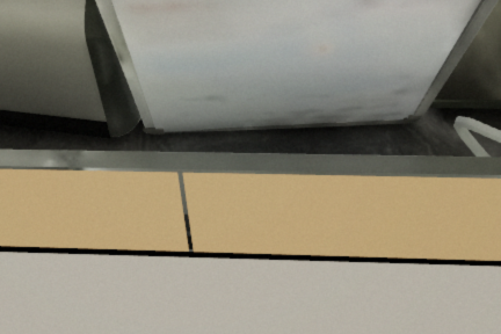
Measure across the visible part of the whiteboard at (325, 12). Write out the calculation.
True size ≈ 27.1 cm
Endpoints: (105, 27), (497, 2)
Apparent size = √((497 − 105)² + (27 − 2)²) = 393 px
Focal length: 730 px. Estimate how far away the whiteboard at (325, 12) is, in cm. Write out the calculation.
Depth = focal length × true size ÷ apparent size = 730 × 27.1 ÷ 393 = 50.3 cm
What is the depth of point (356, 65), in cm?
59.3
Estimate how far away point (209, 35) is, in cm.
53.8
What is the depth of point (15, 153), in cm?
60.8
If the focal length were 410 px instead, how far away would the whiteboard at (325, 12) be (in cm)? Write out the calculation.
Depth = focal length × true size ÷ apparent size = 410 × 27.1 ÷ 393 = 28.3 cm
